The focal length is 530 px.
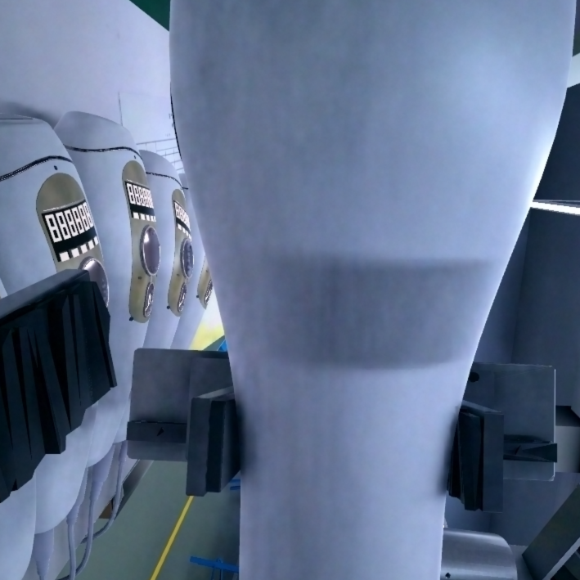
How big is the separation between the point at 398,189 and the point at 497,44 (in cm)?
2.4

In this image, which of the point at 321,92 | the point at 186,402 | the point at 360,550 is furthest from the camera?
the point at 186,402

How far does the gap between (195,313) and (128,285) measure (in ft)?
0.450

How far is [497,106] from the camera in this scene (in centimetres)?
8.1

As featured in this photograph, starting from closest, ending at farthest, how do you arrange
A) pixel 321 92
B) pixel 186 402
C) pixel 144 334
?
pixel 321 92
pixel 186 402
pixel 144 334

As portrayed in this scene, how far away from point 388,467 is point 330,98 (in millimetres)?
69

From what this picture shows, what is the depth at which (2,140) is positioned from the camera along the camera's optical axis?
0.191 meters

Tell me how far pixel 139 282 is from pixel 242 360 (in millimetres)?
191

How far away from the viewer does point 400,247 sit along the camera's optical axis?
3.48 inches

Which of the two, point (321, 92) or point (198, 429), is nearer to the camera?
point (321, 92)

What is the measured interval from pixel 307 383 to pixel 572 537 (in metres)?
0.678

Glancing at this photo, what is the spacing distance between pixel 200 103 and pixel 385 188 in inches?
1.35

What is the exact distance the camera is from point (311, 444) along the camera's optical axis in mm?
102

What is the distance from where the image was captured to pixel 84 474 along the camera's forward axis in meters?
0.306

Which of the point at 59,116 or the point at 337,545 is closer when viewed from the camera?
the point at 337,545

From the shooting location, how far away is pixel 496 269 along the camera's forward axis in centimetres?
9.9

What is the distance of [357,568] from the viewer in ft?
0.337

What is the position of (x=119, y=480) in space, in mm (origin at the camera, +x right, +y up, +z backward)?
(-124, -139, -380)

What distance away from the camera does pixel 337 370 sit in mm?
97

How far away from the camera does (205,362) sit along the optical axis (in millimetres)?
193

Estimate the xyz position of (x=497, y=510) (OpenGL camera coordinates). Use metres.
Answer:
(0.042, -0.044, -0.102)

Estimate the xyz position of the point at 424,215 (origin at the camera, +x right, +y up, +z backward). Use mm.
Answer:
(22, 12, -86)

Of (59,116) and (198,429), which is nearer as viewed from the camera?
(198,429)
